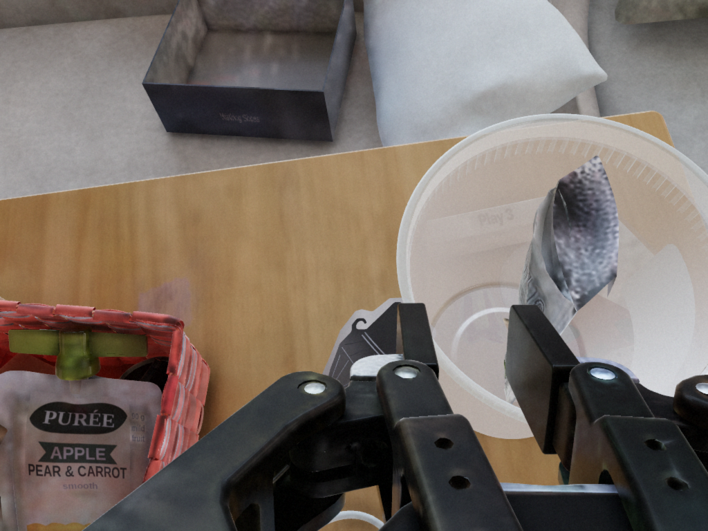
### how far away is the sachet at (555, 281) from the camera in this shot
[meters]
Roughly 0.221 m from the viewpoint.

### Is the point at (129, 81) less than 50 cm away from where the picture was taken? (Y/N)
N.

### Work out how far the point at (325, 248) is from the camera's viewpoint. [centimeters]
It's roughly 36.7 cm from the lens.

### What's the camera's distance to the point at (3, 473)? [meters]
Estimated at 0.287 m.

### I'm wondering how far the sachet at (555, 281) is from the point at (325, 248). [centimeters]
approx 17.1 cm

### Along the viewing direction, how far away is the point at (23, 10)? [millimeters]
1260 mm.

